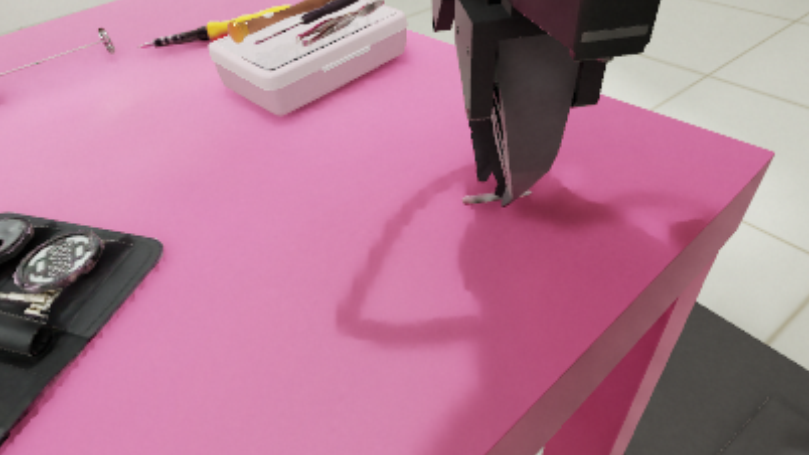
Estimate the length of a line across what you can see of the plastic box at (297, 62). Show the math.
Real span ≈ 12.3 cm
Endpoints: (225, 84), (406, 30)
Span in pixels = √((406 - 225)² + (84 - 30)²) = 189 px
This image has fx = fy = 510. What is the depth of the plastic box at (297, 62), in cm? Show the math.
Distance from the camera = focal length · real span / span in pixels = 510 · 12.3 / 189 = 33.2 cm
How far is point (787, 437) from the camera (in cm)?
51.2
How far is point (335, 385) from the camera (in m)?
0.17
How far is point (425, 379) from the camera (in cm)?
16.5
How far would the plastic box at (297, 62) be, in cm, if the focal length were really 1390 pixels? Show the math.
Distance from the camera = focal length · real span / span in pixels = 1390 · 12.3 / 189 = 90.5 cm
